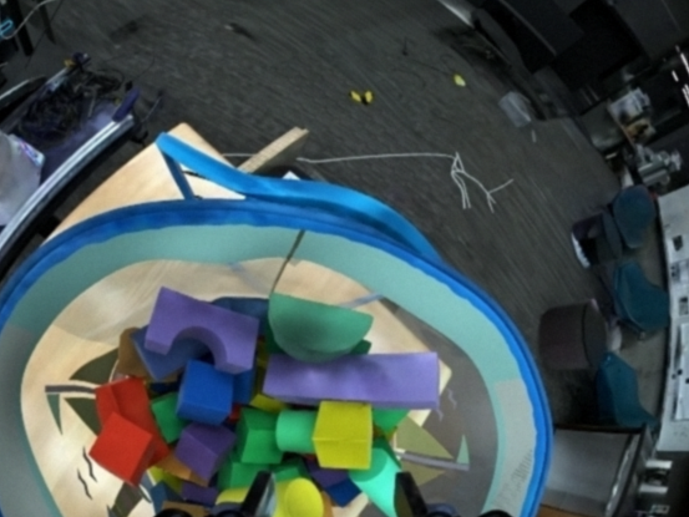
[request] Need the green half round block at [320, 327]'s length.
[reply] 64 mm
[request] Is the green half round block at [320, 327]'s width under 94 mm? True or false?
[reply] true
[request] Can you see whether the light brown slab at [280, 148] or the yellow cube at [337, 436] is farther from the camera?
[reply] the light brown slab
[request] What is the depth value of the purple arch at [173, 319]?
[reply] 176 mm
